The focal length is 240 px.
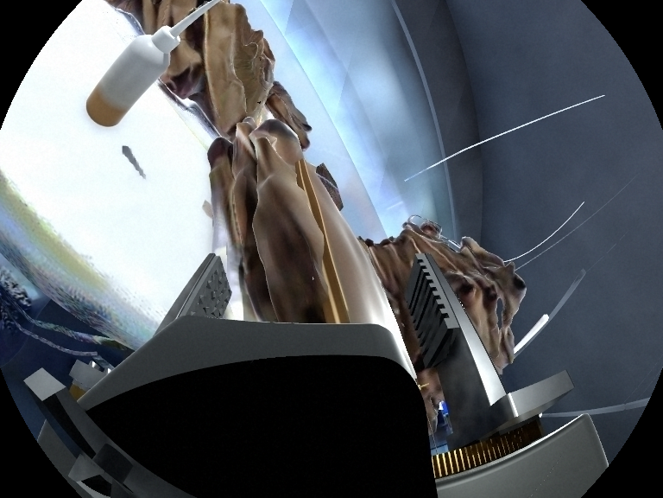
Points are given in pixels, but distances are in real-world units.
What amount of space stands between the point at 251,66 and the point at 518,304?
980 mm

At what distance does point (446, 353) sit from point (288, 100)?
1.657m

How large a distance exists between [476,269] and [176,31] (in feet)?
2.810

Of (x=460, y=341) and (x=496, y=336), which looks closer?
(x=460, y=341)

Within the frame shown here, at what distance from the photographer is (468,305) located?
0.522 metres

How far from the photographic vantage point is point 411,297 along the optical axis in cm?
9.7

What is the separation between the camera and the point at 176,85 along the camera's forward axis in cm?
29.7

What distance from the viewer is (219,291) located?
0.304 ft

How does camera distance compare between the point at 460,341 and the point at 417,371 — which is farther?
the point at 417,371

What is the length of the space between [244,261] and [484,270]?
2.295 feet

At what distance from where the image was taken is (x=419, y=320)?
86mm

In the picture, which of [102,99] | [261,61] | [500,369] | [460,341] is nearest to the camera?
[460,341]

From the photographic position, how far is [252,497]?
0.018 m

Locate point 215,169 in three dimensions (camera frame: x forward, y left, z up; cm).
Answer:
(34.7, 18.8, 12.9)

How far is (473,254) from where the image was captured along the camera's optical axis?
2.325ft

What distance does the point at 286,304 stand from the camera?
6.90 inches

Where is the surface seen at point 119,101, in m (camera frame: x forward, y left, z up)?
(0.145, 0.214, 0.149)

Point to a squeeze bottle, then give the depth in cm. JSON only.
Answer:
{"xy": [143, 67], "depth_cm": 13.1}
